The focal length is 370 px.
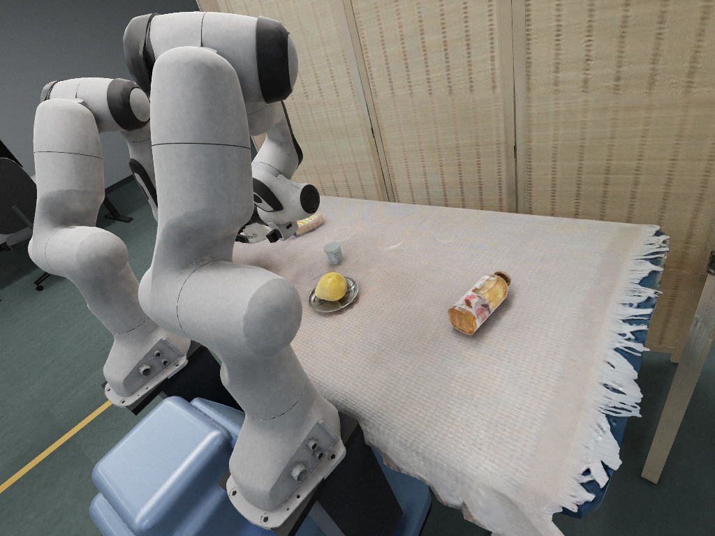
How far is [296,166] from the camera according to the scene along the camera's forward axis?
917mm

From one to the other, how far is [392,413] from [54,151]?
0.797 m

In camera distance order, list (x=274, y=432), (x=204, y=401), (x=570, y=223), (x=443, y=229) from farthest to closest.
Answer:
(x=443, y=229)
(x=570, y=223)
(x=204, y=401)
(x=274, y=432)

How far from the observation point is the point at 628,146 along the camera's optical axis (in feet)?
3.305

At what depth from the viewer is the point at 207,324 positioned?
419 millimetres

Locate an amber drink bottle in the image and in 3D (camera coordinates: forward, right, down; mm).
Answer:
[482,306], at (754, 251, 77)

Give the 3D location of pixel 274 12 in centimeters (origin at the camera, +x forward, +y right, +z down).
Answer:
(121.8, -27.1, -83.0)

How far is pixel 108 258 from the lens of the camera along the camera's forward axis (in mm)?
717

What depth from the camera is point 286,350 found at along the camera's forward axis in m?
0.526

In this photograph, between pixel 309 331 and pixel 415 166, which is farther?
pixel 415 166

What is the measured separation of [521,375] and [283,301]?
478 mm

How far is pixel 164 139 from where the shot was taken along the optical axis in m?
0.403

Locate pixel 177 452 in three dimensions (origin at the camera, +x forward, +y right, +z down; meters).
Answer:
(0.704, -0.338, 0.347)

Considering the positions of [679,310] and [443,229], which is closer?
[443,229]

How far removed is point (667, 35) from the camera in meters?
0.845

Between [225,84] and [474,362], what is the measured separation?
614mm

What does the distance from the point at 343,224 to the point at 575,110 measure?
74.1 cm

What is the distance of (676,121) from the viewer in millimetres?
936

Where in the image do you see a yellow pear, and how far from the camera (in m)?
(332, 281), 0.930 m
